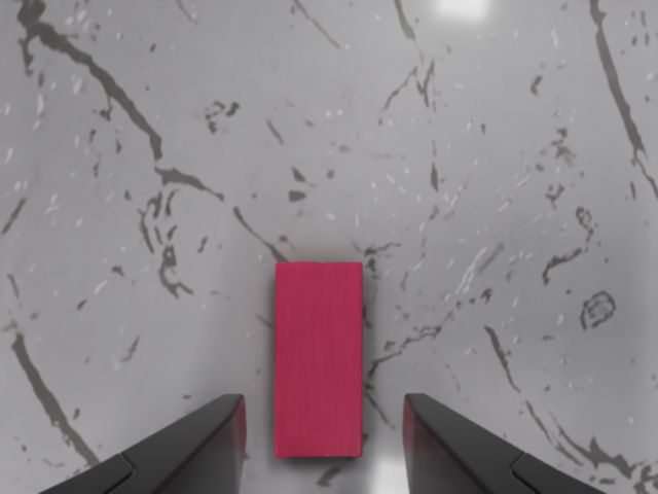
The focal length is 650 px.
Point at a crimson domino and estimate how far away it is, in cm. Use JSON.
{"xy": [323, 351], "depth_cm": 14.6}
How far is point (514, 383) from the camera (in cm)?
15.5
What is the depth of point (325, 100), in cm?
15.5
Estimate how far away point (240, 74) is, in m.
0.154
